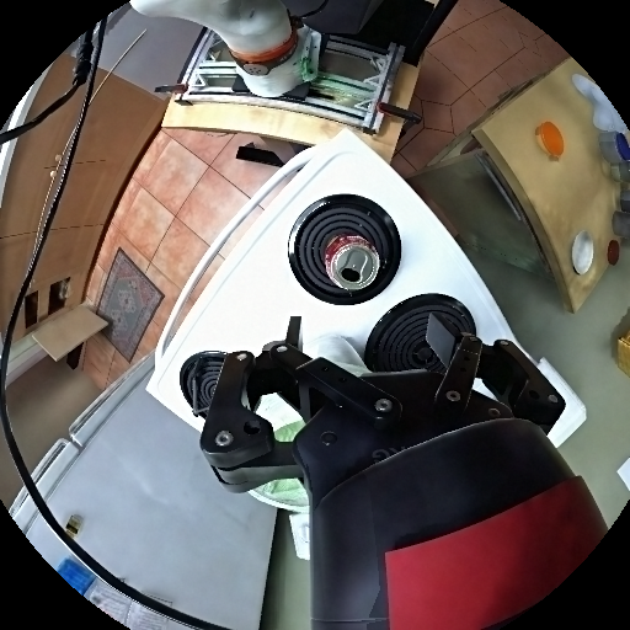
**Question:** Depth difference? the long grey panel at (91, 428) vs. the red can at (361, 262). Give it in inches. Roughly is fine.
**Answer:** 8 in

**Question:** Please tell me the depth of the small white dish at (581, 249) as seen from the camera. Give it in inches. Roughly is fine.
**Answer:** 14 in

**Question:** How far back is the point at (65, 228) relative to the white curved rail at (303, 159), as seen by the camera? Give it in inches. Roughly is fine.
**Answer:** 18 in

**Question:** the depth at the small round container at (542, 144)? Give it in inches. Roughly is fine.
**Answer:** 11 in

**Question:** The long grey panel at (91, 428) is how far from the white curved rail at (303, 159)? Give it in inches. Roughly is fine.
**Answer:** 36 in

